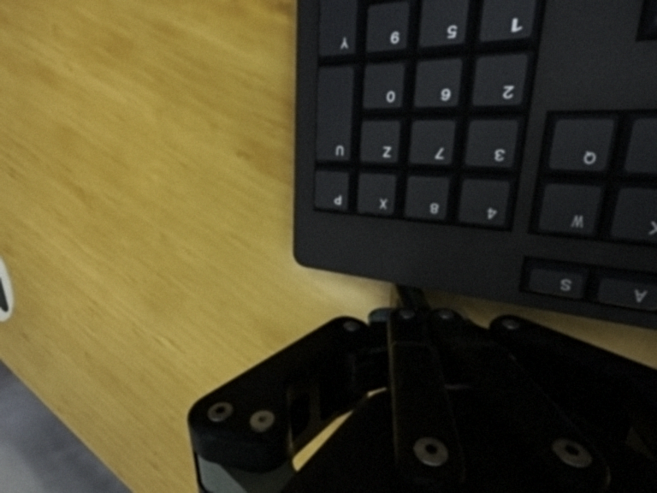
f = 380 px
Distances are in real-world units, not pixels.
* **the point at (318,151)–the point at (443,389) distance:** 100 mm
* **the point at (6,80)–the point at (354,213) distance:** 287 mm
* **the point at (234,466)–the point at (70,90) distance:** 261 mm
* **depth reading for the point at (6,80):** 269 mm
* **the point at (70,90) distance to camera:** 241 mm
* **the point at (443,389) observed depth:** 83 mm
